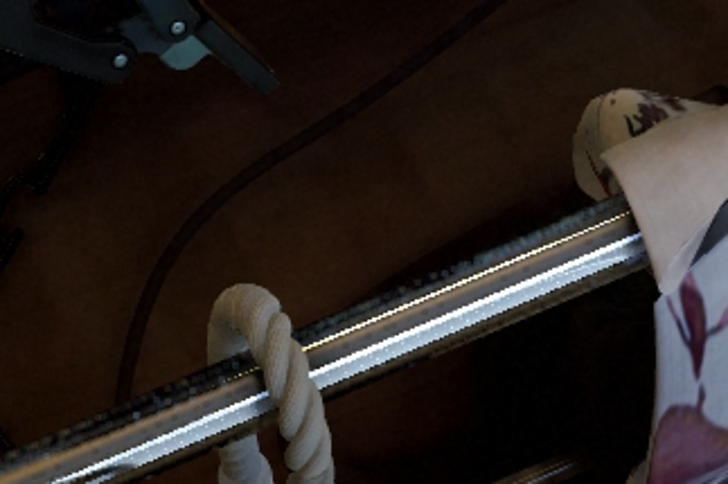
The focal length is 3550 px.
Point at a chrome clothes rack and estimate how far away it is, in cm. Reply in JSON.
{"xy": [528, 289], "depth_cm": 95.6}
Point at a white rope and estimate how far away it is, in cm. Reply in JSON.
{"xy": [287, 379], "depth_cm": 92.8}
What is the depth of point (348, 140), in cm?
190.7
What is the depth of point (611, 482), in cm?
171.3
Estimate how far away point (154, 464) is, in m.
0.94
